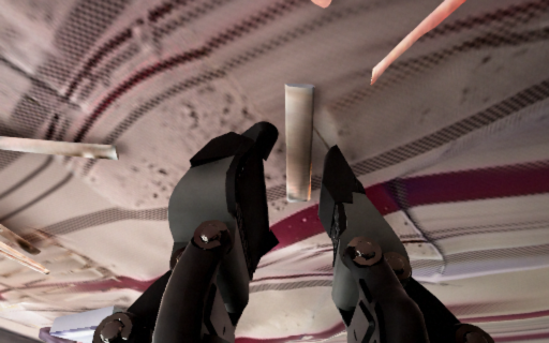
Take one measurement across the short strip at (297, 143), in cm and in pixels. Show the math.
True size ~ 1.1 cm
Endpoints: (286, 143), (312, 143)
Apparent size = 312 - 286 = 26 px
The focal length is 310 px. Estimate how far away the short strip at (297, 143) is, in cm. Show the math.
Distance = focal length * true size / apparent size = 310 * 1.1 / 26 = 13.1 cm
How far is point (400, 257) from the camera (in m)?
0.088
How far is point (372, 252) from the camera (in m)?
0.081
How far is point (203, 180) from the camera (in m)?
0.087
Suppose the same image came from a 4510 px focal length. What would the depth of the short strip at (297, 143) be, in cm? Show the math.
Distance = focal length * true size / apparent size = 4510 * 1.1 / 26 = 190.8 cm
